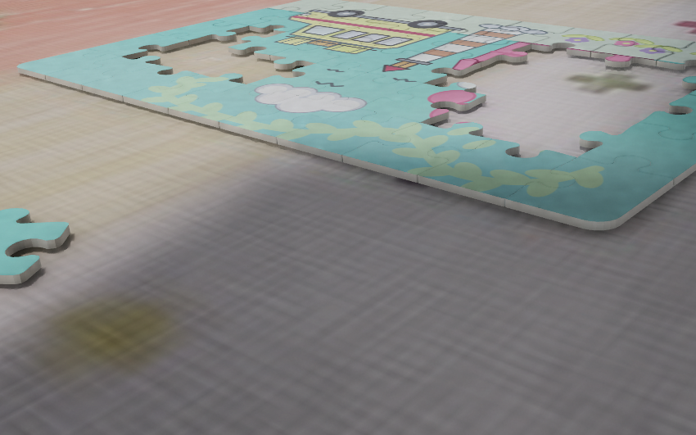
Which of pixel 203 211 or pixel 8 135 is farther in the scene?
pixel 8 135

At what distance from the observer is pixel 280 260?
10.7cm

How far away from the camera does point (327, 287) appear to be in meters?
0.100

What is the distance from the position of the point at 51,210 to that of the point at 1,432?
5.3 cm

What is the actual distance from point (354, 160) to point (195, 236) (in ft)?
0.101

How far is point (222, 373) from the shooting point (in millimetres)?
85

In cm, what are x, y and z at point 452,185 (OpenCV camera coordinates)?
(1.5, -0.5, 12.2)

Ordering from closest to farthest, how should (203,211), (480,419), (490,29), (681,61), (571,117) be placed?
(480,419), (203,211), (571,117), (681,61), (490,29)

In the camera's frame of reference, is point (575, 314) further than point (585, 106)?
No

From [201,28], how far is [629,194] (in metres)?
0.149

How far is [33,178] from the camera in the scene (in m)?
0.139

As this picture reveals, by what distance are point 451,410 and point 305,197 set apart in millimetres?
54

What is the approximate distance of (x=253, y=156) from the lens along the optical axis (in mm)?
142

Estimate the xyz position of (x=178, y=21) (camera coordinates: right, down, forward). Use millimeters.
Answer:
(-50, -57, 253)

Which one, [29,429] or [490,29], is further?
[490,29]

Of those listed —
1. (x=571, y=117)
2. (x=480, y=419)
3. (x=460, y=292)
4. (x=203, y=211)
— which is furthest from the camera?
(x=571, y=117)

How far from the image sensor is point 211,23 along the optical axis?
0.238m

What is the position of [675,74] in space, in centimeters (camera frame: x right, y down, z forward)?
(6.7, -2.9, 17.5)

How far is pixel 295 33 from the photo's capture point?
22.1 cm

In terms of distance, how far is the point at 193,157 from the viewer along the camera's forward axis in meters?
0.143

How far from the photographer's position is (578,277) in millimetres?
99

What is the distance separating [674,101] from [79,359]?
0.365 ft

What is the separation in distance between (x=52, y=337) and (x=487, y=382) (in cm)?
4.7
